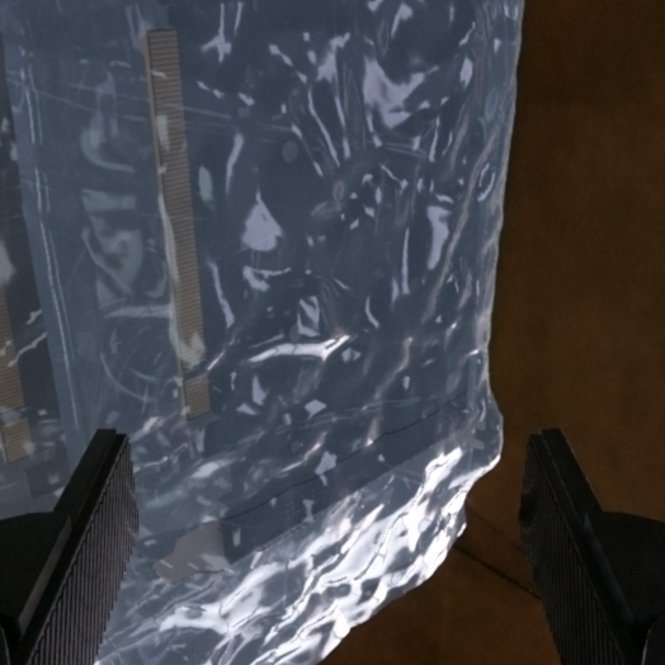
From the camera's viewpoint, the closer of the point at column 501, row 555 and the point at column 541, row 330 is the point at column 541, row 330.
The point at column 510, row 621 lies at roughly 0.290 m from the camera.
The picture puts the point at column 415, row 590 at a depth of 0.303 m.
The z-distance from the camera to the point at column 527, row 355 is 0.273 m.
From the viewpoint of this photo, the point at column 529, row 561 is 0.127 m away.
